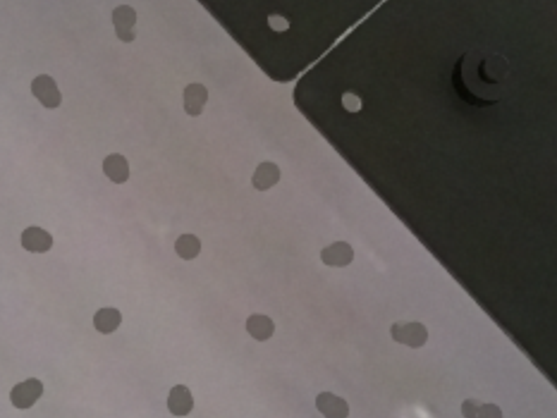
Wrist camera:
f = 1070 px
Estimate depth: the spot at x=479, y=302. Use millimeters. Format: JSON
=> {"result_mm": 248}
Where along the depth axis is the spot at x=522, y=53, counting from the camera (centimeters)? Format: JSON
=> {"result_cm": 25.1}
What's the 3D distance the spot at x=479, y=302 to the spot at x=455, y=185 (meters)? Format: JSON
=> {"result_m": 0.027}
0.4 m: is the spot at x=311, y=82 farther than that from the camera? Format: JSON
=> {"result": false}
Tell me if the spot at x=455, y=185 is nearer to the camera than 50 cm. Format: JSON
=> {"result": true}
